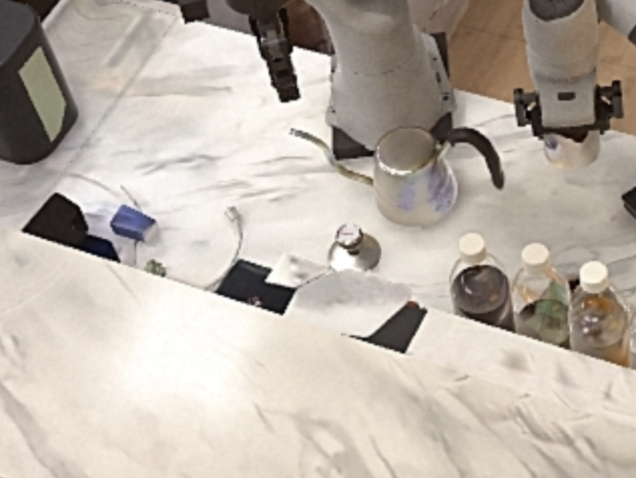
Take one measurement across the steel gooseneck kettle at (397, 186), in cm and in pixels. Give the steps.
Actual span: about 13.0 cm
Opposite edges: (396, 128), (398, 224)
Apparent span = sqrt((398 - 396)^2 + (224 - 128)^2) = 96 px
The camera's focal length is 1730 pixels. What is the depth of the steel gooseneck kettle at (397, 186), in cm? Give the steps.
Depth = focal length * actual span / apparent span = 1730 * 13.0 / 96 = 234.3 cm
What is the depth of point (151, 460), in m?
1.90
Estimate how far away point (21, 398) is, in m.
1.97
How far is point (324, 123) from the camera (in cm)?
248.4
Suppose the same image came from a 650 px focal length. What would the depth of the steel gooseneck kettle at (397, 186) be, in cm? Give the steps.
Depth = focal length * actual span / apparent span = 650 * 13.0 / 96 = 88.0 cm
